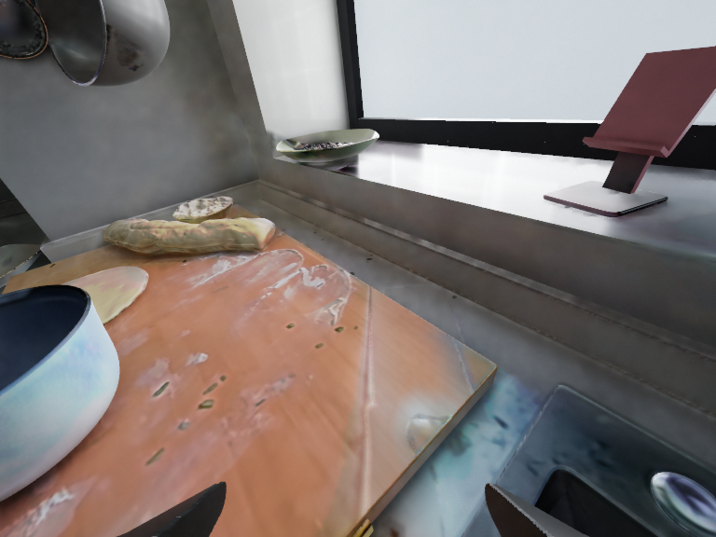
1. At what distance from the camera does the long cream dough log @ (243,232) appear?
456 mm
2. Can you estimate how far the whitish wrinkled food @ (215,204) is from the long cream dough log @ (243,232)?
167 mm
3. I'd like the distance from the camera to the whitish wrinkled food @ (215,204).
568 mm
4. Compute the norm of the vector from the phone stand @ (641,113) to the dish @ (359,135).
480 mm
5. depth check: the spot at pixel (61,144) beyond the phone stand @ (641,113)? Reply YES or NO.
YES
